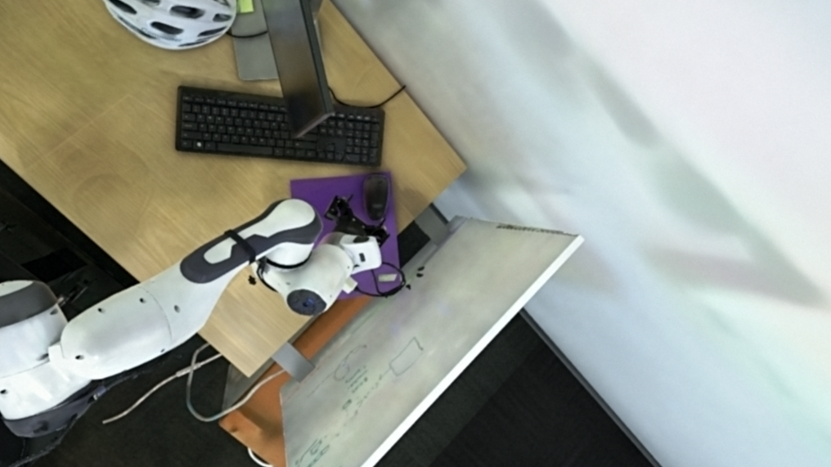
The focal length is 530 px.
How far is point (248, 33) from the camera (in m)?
1.17
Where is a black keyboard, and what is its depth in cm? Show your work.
Pixel: (267, 130)
Edge pixels: (176, 118), (383, 136)
Apparent span = sqrt((383 - 176)**2 + (136 - 118)**2) = 208 px
Real span ~ 44.8 cm
Depth = focal length * real span / apparent span = 530 * 44.8 / 208 = 114.2 cm
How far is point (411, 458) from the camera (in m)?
2.15
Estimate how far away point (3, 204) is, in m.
1.58
